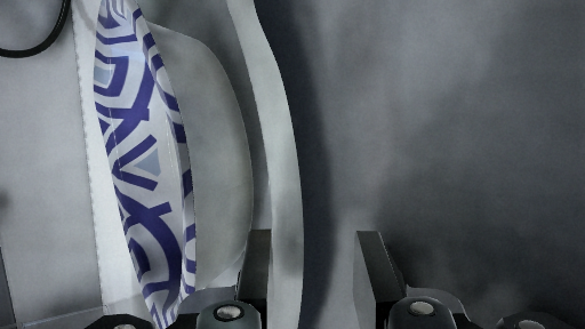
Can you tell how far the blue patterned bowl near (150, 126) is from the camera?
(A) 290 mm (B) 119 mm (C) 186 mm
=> A
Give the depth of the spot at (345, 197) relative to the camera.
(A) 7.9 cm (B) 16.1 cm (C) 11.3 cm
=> B
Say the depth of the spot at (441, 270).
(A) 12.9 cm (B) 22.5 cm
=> A
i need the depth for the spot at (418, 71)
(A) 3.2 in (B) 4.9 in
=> B
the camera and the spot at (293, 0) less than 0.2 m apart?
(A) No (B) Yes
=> B
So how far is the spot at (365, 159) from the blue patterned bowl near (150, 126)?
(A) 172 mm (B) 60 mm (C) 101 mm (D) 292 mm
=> A
